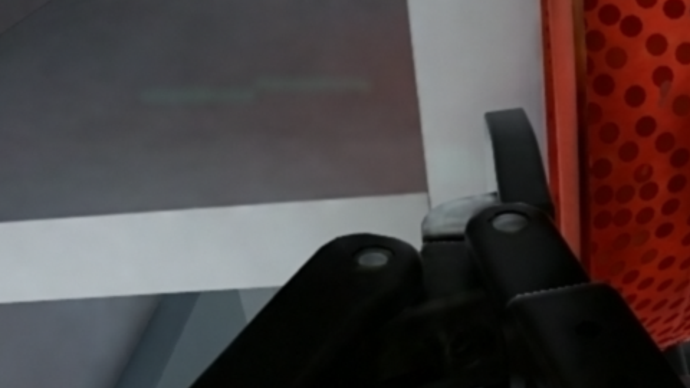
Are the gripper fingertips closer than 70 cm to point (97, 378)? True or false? True
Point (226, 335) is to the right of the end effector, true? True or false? False
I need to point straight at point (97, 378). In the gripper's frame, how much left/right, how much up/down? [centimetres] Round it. Left by 18 cm, then down by 21 cm
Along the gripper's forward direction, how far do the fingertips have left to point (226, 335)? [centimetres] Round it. 30 cm
